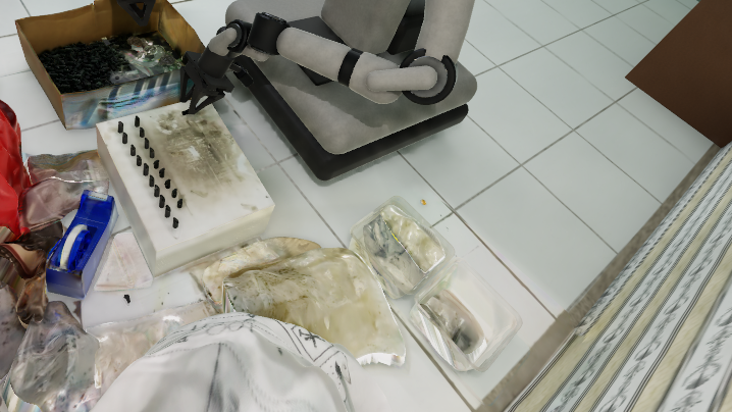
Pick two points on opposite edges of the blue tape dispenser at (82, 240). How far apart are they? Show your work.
True size: about 17.6 cm
Endpoints: (60, 294), (102, 193)
Apparent size = sqrt((102 - 60)^2 + (294 - 193)^2) = 109 px
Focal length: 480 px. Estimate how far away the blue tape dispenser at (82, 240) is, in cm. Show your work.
Distance = focal length * true size / apparent size = 480 * 17.6 / 109 = 77.5 cm
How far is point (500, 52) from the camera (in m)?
1.660
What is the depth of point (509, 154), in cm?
132.6
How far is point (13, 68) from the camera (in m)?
1.092
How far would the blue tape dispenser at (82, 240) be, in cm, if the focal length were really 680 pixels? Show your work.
Distance = focal length * true size / apparent size = 680 * 17.6 / 109 = 109.8 cm
